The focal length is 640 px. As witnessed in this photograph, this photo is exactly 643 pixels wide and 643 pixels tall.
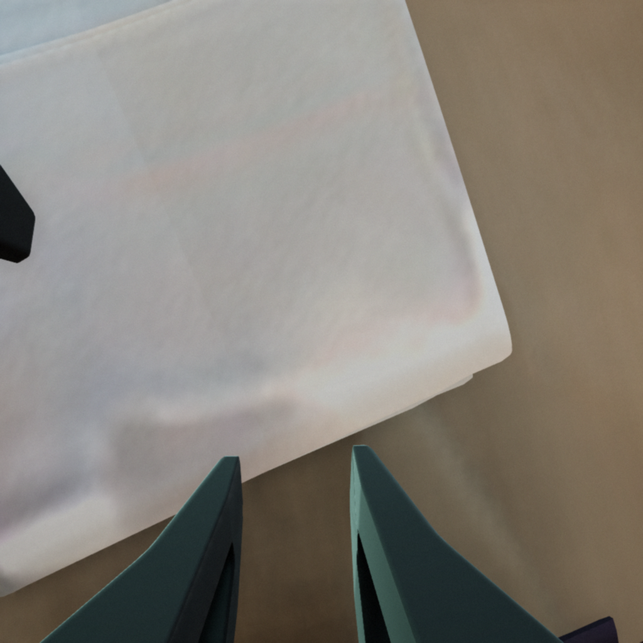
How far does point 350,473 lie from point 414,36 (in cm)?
14.6

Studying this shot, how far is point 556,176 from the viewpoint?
10.13 inches

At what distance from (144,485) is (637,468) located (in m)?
0.183

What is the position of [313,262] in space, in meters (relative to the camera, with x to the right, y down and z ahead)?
(-0.002, -0.016, 0.171)

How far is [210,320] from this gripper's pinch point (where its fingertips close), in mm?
68

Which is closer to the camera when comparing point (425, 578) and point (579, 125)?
point (425, 578)

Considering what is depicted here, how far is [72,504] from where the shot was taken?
0.169m

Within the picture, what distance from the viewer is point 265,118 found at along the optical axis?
0.177m

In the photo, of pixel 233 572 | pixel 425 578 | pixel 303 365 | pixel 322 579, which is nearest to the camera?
pixel 425 578

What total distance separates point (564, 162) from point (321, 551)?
179 millimetres

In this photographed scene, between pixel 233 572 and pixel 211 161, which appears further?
pixel 211 161

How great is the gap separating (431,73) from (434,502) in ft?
0.552

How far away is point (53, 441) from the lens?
170mm

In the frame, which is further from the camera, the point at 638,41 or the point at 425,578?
the point at 638,41

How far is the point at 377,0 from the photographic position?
179mm

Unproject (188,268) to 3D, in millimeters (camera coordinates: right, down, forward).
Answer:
(-36, -14, 174)

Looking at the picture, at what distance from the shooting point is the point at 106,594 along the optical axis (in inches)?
2.77

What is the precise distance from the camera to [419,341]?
163mm

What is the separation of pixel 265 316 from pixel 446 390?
0.056 m

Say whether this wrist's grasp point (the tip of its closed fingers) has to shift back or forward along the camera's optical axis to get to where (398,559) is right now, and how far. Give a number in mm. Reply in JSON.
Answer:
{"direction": "back", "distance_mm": 43}

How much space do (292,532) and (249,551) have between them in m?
0.016

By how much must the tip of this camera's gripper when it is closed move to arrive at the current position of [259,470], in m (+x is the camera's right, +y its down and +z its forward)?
(-0.012, 0.012, 0.056)

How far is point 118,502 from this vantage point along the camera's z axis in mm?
169

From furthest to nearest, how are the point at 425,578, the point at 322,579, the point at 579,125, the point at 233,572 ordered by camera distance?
1. the point at 579,125
2. the point at 322,579
3. the point at 233,572
4. the point at 425,578

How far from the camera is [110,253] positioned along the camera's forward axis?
0.175m

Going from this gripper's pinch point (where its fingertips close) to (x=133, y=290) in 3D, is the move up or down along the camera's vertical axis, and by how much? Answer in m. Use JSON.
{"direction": "up", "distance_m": 0.037}

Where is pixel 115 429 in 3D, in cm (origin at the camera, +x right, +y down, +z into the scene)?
(-5.5, 2.9, 17.0)
